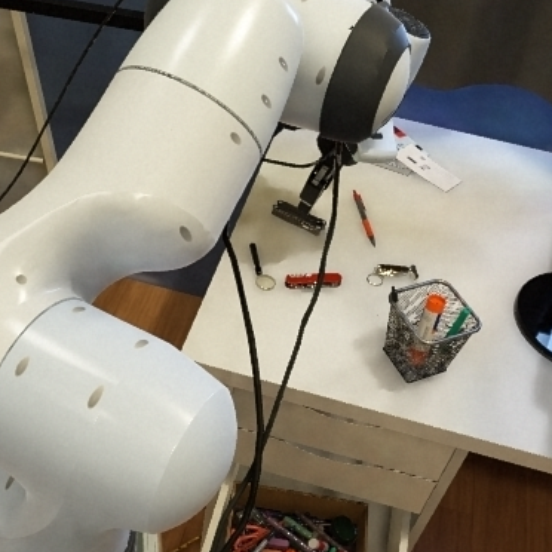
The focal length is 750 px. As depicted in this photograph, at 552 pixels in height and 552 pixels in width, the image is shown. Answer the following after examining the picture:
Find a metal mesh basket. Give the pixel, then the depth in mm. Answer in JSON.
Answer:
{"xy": [395, 350], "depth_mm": 1064}

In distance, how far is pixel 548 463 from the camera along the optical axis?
1.02 m

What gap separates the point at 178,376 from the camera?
416 mm

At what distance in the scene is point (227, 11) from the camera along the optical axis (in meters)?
0.47

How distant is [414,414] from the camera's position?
3.369 feet

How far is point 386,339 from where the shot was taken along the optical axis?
42.61 inches

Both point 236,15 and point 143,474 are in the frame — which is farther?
point 236,15

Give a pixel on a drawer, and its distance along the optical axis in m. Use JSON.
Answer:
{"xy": [294, 457], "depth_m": 1.174}

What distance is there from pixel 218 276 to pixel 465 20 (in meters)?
0.59

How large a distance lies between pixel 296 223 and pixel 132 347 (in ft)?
2.84

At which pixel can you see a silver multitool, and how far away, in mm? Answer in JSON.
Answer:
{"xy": [297, 215], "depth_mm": 1269}

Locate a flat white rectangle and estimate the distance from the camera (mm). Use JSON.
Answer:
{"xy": [422, 162], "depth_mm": 1443}

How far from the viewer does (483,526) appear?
1.73m

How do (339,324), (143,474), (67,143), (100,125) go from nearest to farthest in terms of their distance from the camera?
(143,474) → (100,125) → (339,324) → (67,143)

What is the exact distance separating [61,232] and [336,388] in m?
0.67

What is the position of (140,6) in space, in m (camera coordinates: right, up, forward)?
(-0.282, 0.559, 1.560)

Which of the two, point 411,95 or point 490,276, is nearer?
point 490,276

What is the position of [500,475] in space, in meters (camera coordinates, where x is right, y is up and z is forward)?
(0.541, -0.481, 1.831)

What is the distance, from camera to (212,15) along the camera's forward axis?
465 mm

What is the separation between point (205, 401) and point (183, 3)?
0.25 m

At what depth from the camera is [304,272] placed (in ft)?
3.93
